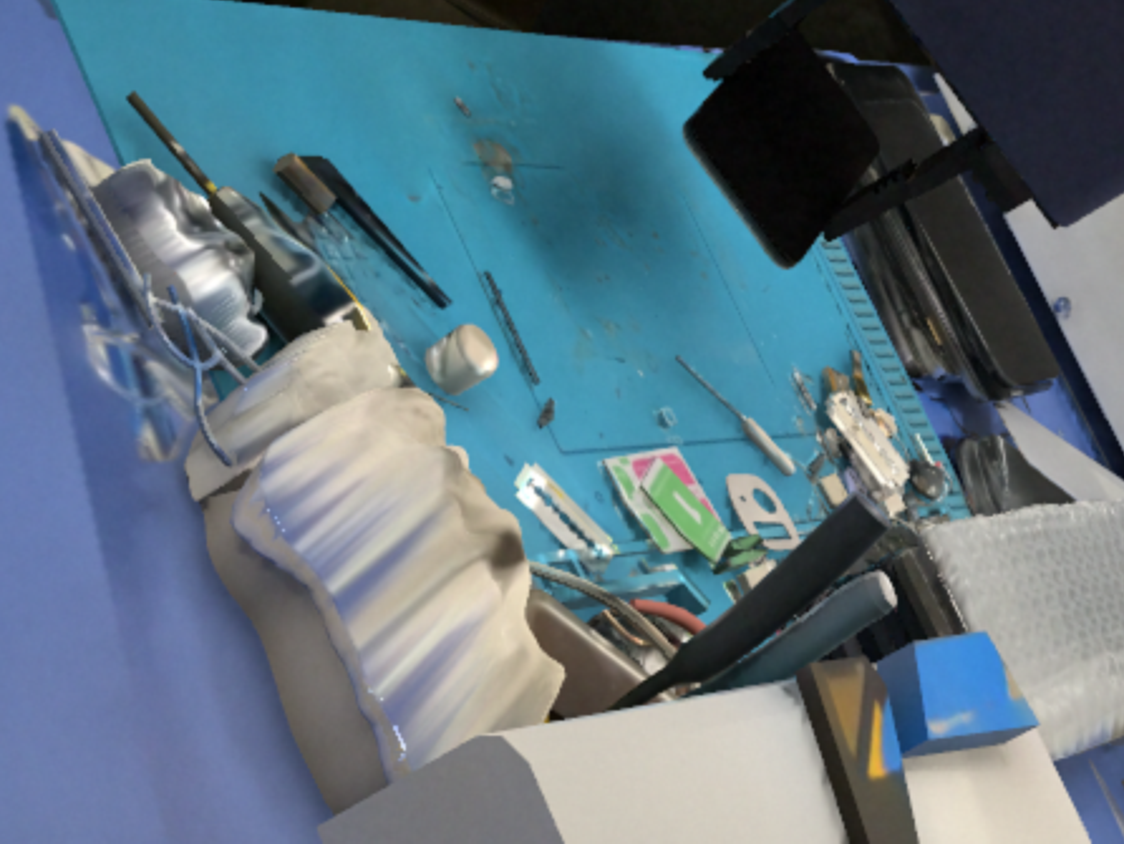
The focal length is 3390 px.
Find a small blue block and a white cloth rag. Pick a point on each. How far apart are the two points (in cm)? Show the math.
Small blue block: at (963, 714), depth ≈ 95.3 cm
White cloth rag: at (379, 678), depth ≈ 92.6 cm
Offset in the image plane ≈ 16.5 cm
Depth offset = 95.3 − 92.6 = 2.7 cm
Straight-line distance = √(offset in the image plane² + depth offset²) = √(16.5² + 2.7²) = 16.7 cm
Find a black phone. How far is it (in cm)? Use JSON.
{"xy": [800, 142], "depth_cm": 119.2}
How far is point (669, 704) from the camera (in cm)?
87.9
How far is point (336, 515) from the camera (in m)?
0.95
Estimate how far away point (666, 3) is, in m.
3.14
